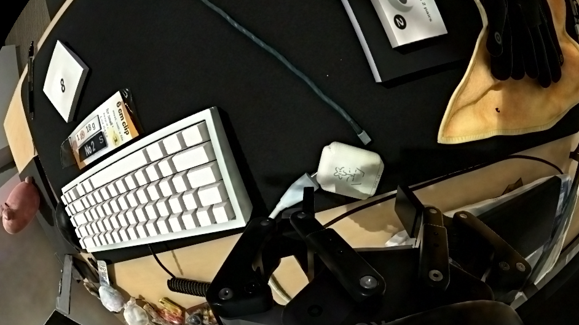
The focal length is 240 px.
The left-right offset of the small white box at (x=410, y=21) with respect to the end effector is 4.4 centimetres to the right.
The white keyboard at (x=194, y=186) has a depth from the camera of 20.2 centimetres.
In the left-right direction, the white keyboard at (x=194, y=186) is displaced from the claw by 14.1 centimetres to the left.
